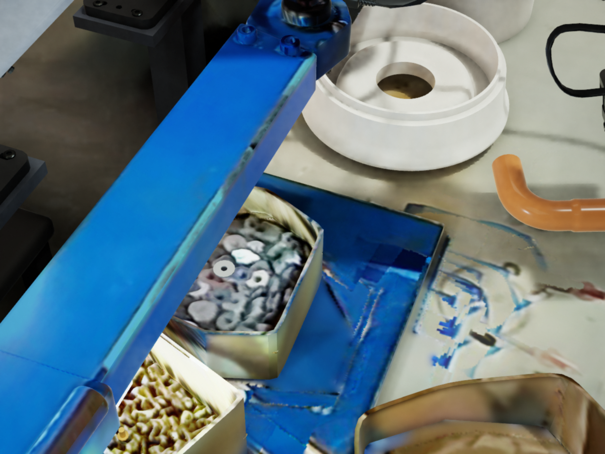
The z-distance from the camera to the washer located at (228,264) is 60.5 cm.
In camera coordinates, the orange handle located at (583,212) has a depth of 63.0 cm.
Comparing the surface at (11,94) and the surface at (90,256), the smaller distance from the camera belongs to the surface at (90,256).
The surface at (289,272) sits 60.2 cm from the camera.
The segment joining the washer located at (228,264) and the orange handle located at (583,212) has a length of 23.7 cm.
